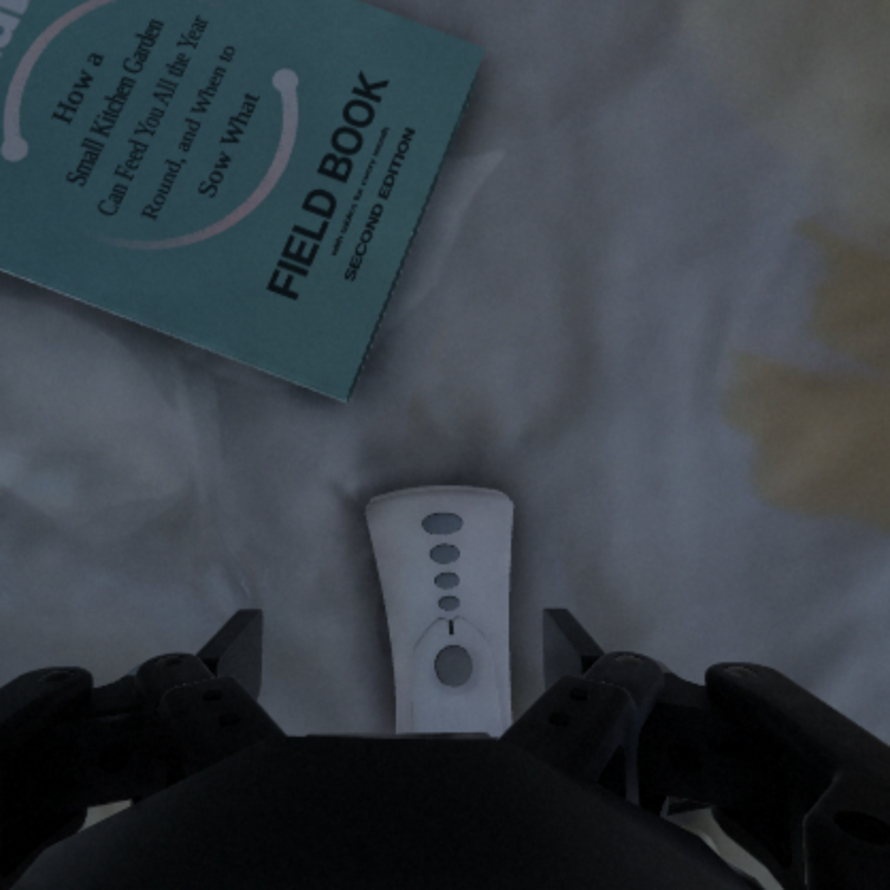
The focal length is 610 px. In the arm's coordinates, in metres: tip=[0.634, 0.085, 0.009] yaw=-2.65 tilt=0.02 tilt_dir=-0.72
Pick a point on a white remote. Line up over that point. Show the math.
White remote: at (420, 573)
Where the gripper would land: (407, 580)
Gap right in the picture ≈ 0.005 m
Gap up in the picture ≈ 0.002 m
Picture right, in the arm's axes = (cos(yaw), sin(yaw)) = (cos(-2.65), sin(-2.65)) = (-0.882, -0.472)
Picture up, in the arm's axes = (-sin(yaw), cos(yaw)) = (0.472, -0.882)
Move = gap right × picture right + gap up × picture up = 0.005 × (-0.882, -0.472) + 0.002 × (0.472, -0.882) = (-0.003, -0.004) m
New position = tip + move = (0.634, 0.085) + (-0.003, -0.004) = (0.631, 0.081) m
Length of the move = √((-0.003)² + (-0.004)²) = 0.005 m
Lined up already (within 0.02 m)? 0.005 < 0.02, so yes
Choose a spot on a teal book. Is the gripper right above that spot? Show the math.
Teal book: at (284, 171)
Where the gripper would land: (407, 580)
Gap right in the picture ≈ -0.051 m
Gap up in the picture ≈ 0.161 m
Picture right, in the arm's axes = (cos(yaw), sin(yaw)) = (cos(-2.65), sin(-2.65)) = (-0.882, -0.472)
Picture up, in the arm's axes = (-sin(yaw), cos(yaw)) = (0.472, -0.882)
Move = gap right × picture right + gap up × picture up = -0.051 × (-0.882, -0.472) + 0.161 × (0.472, -0.882) = (0.121, -0.118) m
New position = tip + move = (0.634, 0.085) + (0.121, -0.118) = (0.755, -0.033) m
Length of the move = √(0.121² + (-0.118)²) = 0.169 m
Lined up (within 0.02 m)? 0.169 ≥ 0.02, so no
